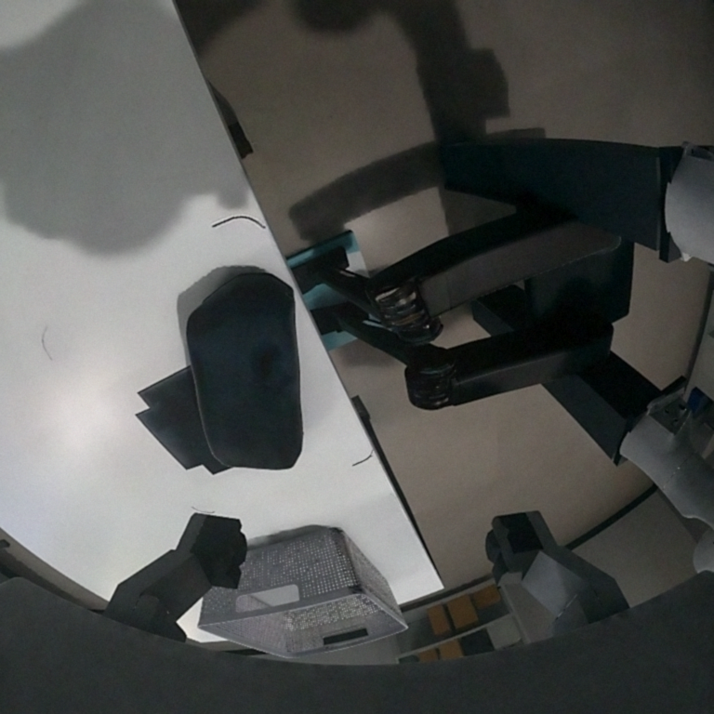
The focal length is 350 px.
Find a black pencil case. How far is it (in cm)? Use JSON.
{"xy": [246, 365], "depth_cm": 26.4}
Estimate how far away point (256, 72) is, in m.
0.716
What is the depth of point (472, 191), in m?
0.834
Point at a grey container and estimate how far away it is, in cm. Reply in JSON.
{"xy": [304, 585], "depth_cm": 42.5}
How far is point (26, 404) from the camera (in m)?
0.292
